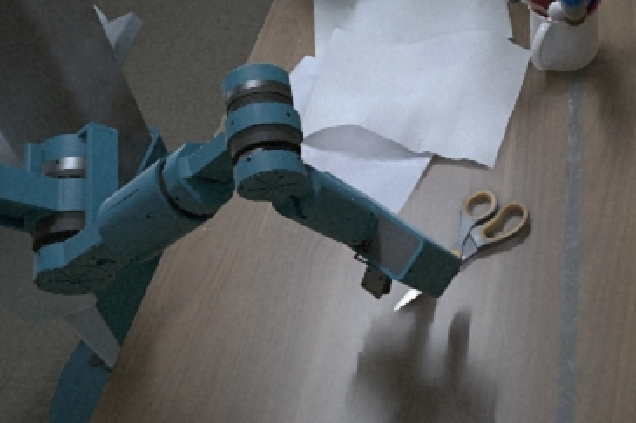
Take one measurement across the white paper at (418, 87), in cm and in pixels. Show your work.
True span ~ 27.2 cm
Edges: (320, 71), (515, 103)
Apparent span = sqrt((515 - 320)**2 + (103 - 71)**2) = 198 px
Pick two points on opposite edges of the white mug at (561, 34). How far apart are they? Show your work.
True span ~ 9.2 cm
Edges: (529, 36), (599, 33)
Apparent span = sqrt((599 - 529)**2 + (36 - 33)**2) = 70 px
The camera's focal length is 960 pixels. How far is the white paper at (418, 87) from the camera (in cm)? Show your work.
Depth = focal length * true span / apparent span = 960 * 27.2 / 198 = 131.9 cm
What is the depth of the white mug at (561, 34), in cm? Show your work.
Depth = focal length * true span / apparent span = 960 * 9.2 / 70 = 126.2 cm
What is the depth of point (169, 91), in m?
2.691
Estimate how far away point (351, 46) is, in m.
1.340
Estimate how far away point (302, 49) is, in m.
1.371
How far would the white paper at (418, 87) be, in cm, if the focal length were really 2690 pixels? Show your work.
Depth = focal length * true span / apparent span = 2690 * 27.2 / 198 = 369.5 cm
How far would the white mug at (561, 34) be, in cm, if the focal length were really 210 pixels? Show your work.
Depth = focal length * true span / apparent span = 210 * 9.2 / 70 = 27.6 cm
